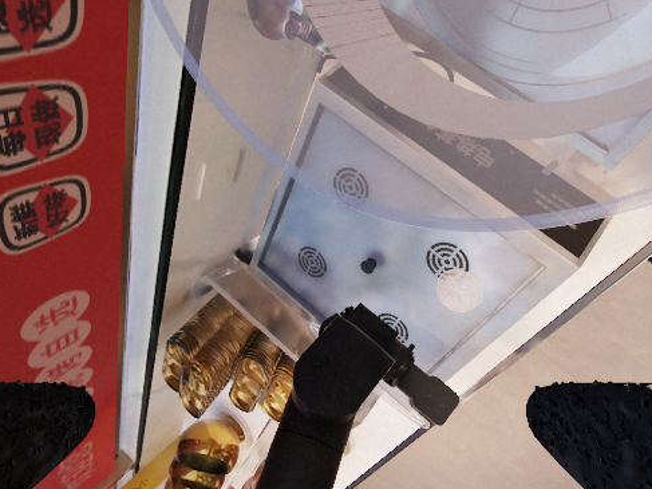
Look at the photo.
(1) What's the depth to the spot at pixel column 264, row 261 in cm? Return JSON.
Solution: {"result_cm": 99.6}
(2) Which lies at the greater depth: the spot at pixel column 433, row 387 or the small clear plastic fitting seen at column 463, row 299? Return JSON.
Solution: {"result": "small clear plastic fitting seen at column 463, row 299"}
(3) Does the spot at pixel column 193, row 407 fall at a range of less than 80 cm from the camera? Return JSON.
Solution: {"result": false}
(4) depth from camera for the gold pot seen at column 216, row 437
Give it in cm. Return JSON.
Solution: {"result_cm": 143.8}
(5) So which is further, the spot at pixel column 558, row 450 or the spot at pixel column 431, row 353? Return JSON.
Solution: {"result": "spot at pixel column 431, row 353"}
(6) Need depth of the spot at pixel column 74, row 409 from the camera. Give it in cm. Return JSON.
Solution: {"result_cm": 8.8}
